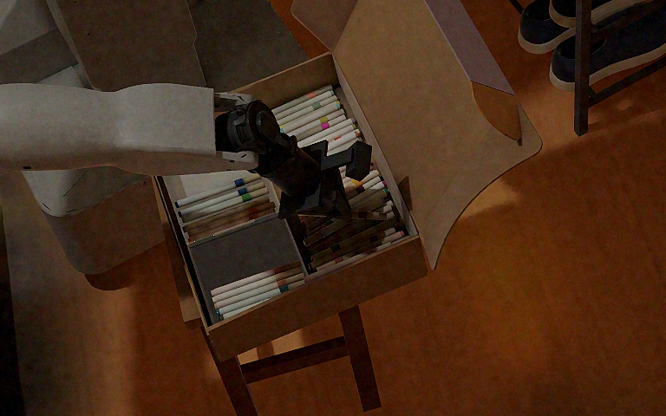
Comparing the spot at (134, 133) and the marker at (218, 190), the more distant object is the marker at (218, 190).
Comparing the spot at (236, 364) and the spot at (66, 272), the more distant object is the spot at (66, 272).
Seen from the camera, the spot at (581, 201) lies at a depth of 264 cm.
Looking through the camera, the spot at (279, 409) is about 250 cm away.
